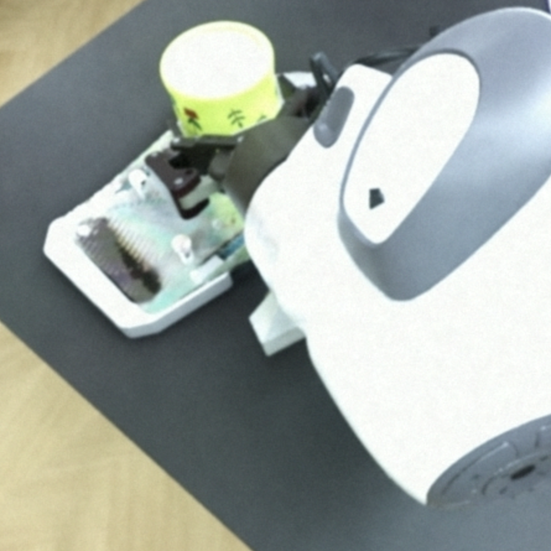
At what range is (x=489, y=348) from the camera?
18.9 cm

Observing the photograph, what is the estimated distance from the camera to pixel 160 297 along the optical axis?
437mm

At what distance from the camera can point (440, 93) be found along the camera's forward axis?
0.633 feet

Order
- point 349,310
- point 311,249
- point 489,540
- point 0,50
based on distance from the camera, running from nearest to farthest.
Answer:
point 349,310 → point 311,249 → point 489,540 → point 0,50

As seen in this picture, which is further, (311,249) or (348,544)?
(348,544)

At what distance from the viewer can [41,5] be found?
6.290 ft

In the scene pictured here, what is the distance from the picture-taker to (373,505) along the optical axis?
1.220 feet

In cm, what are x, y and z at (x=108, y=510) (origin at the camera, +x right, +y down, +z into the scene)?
(-29.8, 41.8, 110.9)

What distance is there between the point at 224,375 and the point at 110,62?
374mm

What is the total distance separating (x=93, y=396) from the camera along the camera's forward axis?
1.406 ft

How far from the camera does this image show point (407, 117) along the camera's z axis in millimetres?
203

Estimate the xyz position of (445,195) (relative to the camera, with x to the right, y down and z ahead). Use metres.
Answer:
(0.054, -0.026, 0.184)

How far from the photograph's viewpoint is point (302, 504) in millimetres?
377

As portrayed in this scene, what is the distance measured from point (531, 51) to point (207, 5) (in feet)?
1.779

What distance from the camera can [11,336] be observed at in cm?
131.0

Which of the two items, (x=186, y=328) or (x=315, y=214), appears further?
(x=186, y=328)

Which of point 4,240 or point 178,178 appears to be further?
point 4,240

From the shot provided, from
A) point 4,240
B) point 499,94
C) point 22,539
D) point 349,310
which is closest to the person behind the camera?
point 499,94

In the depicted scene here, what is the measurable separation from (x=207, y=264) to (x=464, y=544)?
9.81 inches

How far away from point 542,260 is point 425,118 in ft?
0.199

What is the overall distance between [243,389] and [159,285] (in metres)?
0.099

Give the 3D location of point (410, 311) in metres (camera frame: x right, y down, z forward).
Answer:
(0.048, 0.012, 0.210)

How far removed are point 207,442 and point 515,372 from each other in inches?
10.28
